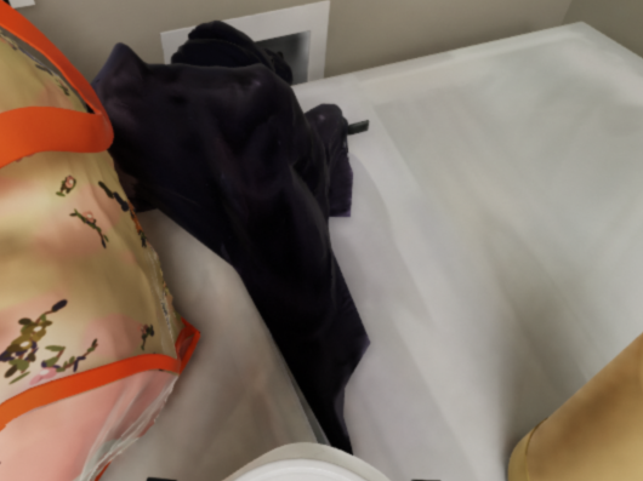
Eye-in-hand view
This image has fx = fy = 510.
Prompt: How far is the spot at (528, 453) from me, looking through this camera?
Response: From the viewpoint of this photo, the spot at (528, 453) is 384 millimetres away.

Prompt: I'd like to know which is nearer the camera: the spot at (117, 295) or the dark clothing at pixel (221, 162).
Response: Comparing the spot at (117, 295) and the dark clothing at pixel (221, 162), the smaller distance from the camera belongs to the spot at (117, 295).

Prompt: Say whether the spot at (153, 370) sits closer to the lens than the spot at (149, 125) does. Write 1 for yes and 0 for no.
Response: 1

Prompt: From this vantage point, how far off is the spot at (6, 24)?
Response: The spot at (6, 24) sits 326 millimetres from the camera.

